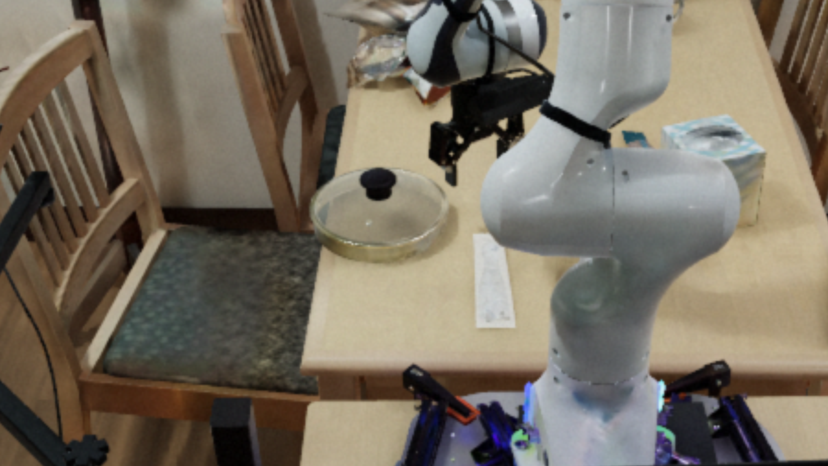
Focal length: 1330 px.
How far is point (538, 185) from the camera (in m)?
1.28
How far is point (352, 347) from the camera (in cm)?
176.2
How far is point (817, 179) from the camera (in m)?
2.56
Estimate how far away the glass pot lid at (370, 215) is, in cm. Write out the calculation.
Physical size ≈ 19.8 cm
Edge pixels: (310, 215), (446, 215)
Size in the image = 446 − 310 = 136 px
Distance from the camera = focal length × physical size ÷ size in the image = 1330 × 19.8 ÷ 136 = 193.6 cm
